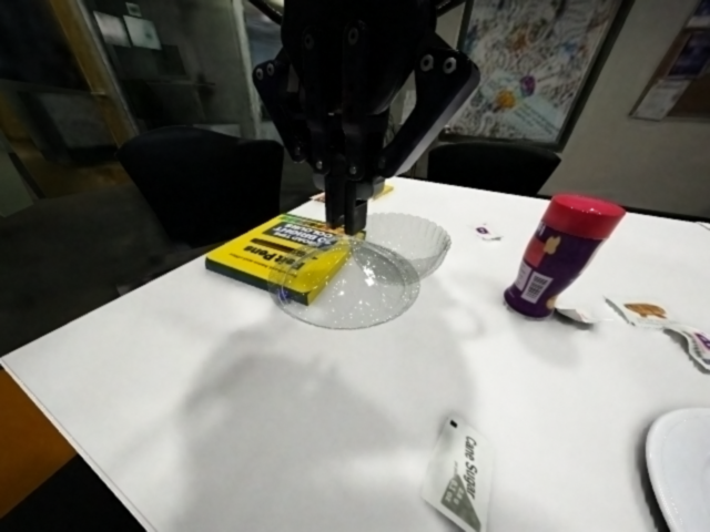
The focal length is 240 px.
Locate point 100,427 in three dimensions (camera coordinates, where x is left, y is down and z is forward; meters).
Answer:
(0.172, 0.109, 0.160)

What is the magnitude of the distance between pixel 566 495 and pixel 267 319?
250 mm

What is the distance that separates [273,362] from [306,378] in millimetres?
33

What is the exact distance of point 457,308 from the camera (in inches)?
10.35

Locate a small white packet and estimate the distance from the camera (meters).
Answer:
(586, 313), 0.260 meters

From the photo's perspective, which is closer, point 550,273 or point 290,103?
point 290,103

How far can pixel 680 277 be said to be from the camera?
32.6 cm

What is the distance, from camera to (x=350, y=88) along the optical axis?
0.116 m

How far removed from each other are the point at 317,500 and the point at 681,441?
0.238 m

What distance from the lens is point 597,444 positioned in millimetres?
160

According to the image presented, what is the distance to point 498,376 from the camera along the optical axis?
0.652ft

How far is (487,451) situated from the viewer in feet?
0.504

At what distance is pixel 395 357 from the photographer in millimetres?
210

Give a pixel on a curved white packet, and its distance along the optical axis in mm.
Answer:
[693, 337], 224 mm

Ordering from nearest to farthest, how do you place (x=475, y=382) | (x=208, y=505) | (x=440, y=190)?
(x=208, y=505), (x=475, y=382), (x=440, y=190)

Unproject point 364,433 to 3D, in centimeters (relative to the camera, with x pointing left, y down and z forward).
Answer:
(-0.6, 11.5, 16.1)

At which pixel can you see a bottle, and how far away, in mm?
(559,262), 211 mm

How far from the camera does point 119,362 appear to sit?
0.198m

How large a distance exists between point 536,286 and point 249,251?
1.093 feet

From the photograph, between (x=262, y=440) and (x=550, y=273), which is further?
(x=550, y=273)
